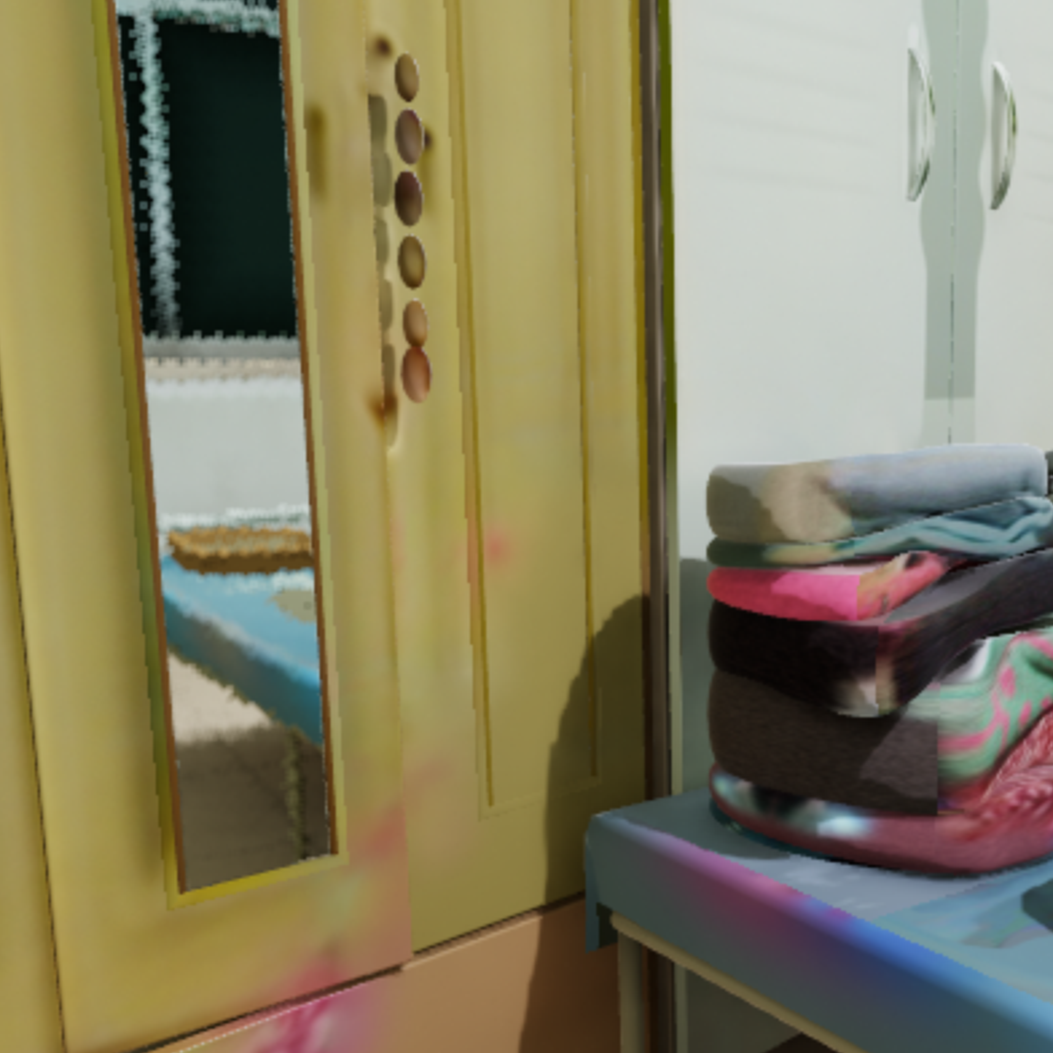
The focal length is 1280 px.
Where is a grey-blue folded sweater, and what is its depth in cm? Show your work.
Pixel: (920, 498)
Edges: (706, 512), (1049, 499)
Span in pixels = sqrt((1049 - 706)^2 + (512 - 499)^2) = 343 px
Actual span ≈ 32.7 cm
Depth = focal length * actual span / span in pixels = 1280 * 32.7 / 343 = 122.0 cm
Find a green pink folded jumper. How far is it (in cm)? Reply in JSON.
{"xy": [987, 699], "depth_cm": 102.9}
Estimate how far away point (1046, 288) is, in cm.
171.5
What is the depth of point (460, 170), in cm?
110.9
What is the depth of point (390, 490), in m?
1.098
